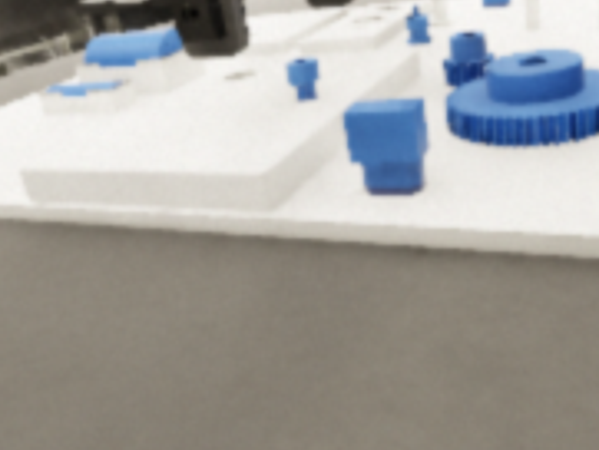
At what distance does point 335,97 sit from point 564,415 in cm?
16.7

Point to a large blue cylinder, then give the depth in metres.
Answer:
(163, 41), 0.380 metres

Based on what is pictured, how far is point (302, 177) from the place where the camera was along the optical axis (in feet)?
0.729

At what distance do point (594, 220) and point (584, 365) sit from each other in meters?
0.050

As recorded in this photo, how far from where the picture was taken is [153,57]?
1.247 ft

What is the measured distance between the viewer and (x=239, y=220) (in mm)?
211

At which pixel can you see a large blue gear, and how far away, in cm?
(517,100), 22.8 cm

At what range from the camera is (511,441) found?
0.119 m

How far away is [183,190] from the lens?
21.8cm

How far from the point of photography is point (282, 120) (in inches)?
9.72

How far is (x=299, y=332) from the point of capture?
6.28 inches

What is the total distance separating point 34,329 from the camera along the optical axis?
0.599ft

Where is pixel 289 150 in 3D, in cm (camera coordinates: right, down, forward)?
(-0.3, -2.4, 21.6)

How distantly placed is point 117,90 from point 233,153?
0.167 metres

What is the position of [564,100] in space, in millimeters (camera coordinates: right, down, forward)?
(87, -41, 224)
